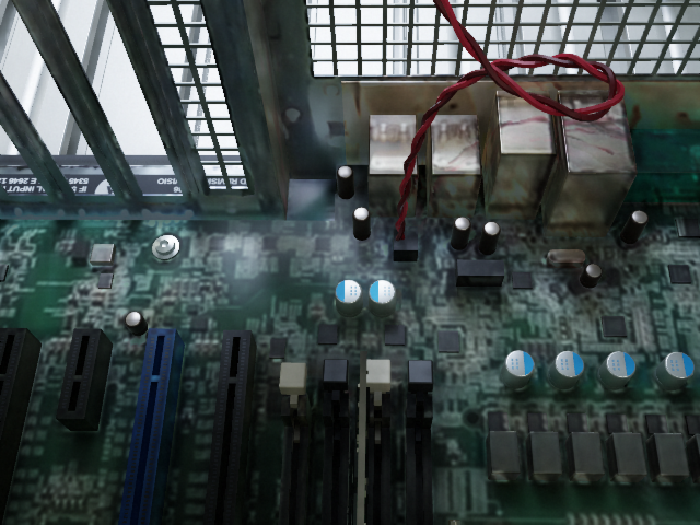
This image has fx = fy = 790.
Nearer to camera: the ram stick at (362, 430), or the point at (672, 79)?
The ram stick at (362, 430)
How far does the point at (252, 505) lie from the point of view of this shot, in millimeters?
About 200 millimeters
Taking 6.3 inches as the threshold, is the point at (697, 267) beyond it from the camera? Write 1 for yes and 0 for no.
1
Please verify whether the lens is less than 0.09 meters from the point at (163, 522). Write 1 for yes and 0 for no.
0
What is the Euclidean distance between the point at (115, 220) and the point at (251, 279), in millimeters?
About 48 millimeters
